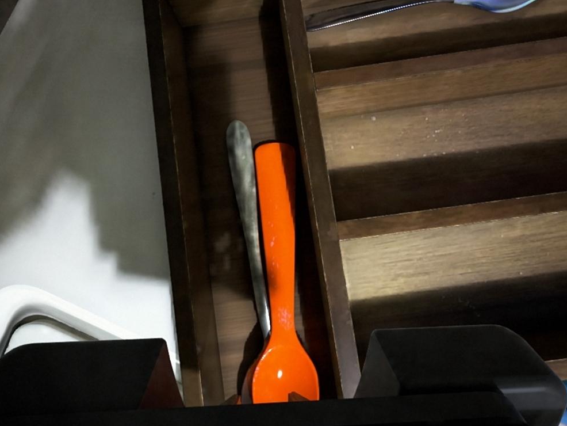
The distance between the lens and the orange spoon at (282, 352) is 197 millimetres.
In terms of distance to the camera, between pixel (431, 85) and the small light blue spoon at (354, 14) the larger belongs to the small light blue spoon at (354, 14).
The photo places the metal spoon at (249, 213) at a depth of 206 millimetres.
